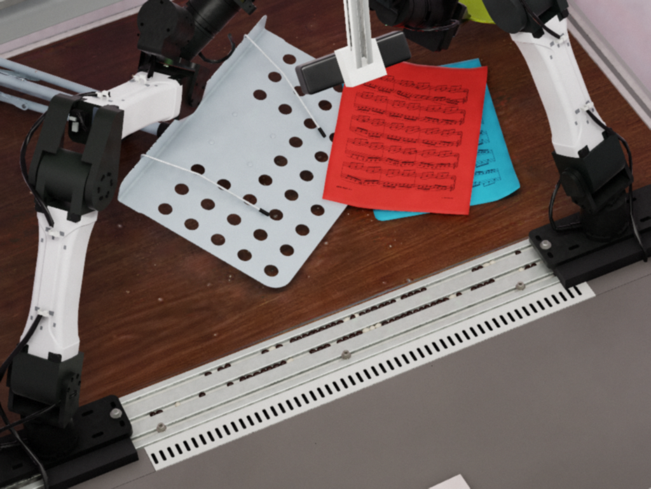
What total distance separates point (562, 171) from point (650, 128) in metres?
0.273

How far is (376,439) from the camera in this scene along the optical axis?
9.122 feet

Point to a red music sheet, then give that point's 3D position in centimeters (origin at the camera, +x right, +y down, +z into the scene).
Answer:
(422,133), at (14.1, -16.1, 313.7)

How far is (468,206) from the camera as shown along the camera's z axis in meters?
3.035

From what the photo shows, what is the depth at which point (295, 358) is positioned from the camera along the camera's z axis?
2.886 m

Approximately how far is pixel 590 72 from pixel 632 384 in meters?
0.592

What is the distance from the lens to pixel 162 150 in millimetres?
3044

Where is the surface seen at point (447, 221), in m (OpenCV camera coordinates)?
(0.171, -0.033, 3.026)

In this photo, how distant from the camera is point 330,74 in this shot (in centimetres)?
227.2

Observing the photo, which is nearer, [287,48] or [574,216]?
[574,216]

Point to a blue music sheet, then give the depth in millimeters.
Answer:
(486,177), 3072 millimeters

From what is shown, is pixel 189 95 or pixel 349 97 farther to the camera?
pixel 349 97

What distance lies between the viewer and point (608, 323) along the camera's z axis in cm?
287.8

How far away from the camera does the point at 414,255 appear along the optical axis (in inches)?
117.61

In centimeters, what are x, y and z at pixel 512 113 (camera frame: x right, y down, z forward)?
(27.4, -19.2, 316.0)

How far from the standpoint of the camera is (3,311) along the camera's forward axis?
2980 mm

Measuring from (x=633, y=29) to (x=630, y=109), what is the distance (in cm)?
11.7

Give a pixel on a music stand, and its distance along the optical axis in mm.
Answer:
[256,135], 3091 mm

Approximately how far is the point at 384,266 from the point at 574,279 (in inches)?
10.37
